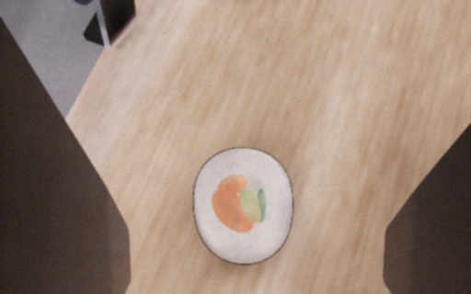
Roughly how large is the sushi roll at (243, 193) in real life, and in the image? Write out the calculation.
Real size: about 3.7 cm
Edges: (243, 147), (243, 264)
Size in the image = 264 - 147 = 117 px
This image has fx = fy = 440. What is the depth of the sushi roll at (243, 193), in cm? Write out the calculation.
Depth = focal length * real size / size in the image = 440 * 3.7 / 117 = 13.9 cm
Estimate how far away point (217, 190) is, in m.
0.140
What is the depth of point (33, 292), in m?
0.051
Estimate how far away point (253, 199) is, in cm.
13.9
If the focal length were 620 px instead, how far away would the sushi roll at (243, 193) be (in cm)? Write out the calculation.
Depth = focal length * real size / size in the image = 620 * 3.7 / 117 = 19.6 cm
